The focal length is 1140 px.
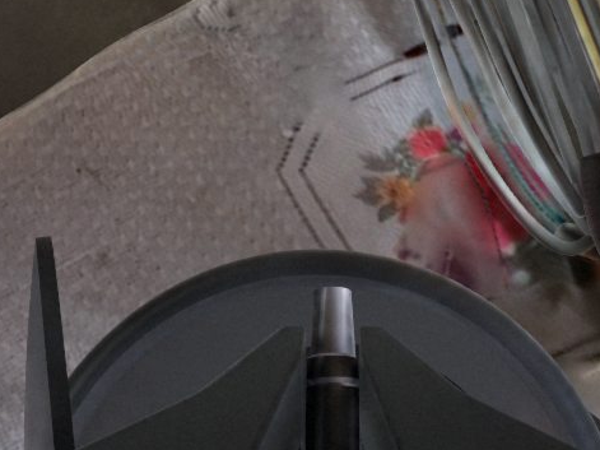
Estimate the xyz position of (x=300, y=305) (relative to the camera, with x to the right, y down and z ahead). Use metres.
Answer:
(0.000, 0.021, 0.306)

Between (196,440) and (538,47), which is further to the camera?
(538,47)

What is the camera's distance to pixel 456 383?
413 mm

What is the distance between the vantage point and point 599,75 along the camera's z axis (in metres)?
0.44

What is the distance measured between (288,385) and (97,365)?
13.0 centimetres

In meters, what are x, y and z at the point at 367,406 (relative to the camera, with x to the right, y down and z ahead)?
(0.006, 0.017, 0.105)

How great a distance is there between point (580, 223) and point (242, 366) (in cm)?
34.9

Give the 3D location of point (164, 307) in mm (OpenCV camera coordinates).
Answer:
(-26, 16, 225)

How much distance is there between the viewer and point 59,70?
1.38 meters

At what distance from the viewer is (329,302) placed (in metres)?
0.13

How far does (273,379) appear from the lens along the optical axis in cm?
9.9

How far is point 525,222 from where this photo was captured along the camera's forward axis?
443 millimetres

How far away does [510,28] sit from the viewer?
1.520 feet

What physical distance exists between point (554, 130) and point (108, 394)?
24.5 centimetres

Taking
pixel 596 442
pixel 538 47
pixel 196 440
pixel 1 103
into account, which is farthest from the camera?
pixel 1 103

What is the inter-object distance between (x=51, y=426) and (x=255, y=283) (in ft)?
0.35

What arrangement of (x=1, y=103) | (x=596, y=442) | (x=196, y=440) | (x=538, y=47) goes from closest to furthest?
(x=196, y=440)
(x=596, y=442)
(x=538, y=47)
(x=1, y=103)

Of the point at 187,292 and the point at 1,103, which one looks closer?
the point at 187,292

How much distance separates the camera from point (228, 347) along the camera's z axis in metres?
0.34

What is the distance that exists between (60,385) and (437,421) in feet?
0.18

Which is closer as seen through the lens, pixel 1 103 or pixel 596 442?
pixel 596 442

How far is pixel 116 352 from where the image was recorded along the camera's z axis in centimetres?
22.2

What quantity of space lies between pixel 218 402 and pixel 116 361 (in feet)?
0.45
